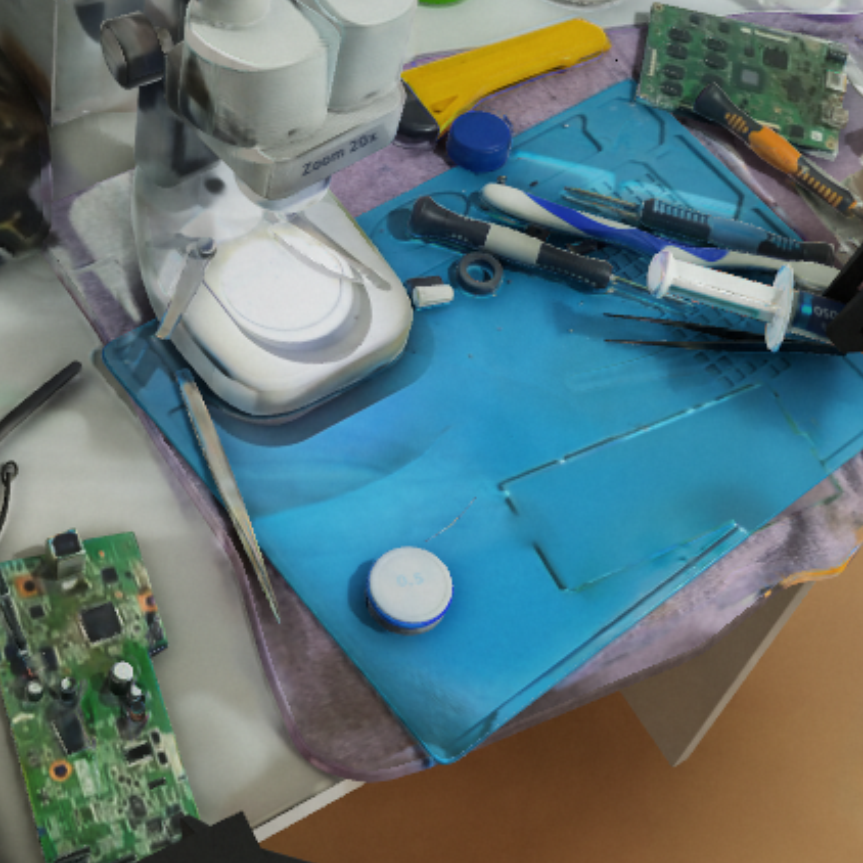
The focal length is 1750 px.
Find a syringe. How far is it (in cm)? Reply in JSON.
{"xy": [810, 318], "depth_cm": 77.2}
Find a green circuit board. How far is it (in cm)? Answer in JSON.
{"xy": [109, 812], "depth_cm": 62.8}
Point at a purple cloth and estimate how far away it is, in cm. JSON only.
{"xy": [810, 549], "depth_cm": 77.2}
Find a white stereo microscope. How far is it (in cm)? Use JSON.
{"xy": [262, 50], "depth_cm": 61.9}
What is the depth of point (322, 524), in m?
0.719
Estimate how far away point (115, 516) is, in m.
0.706
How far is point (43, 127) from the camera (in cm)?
81.2
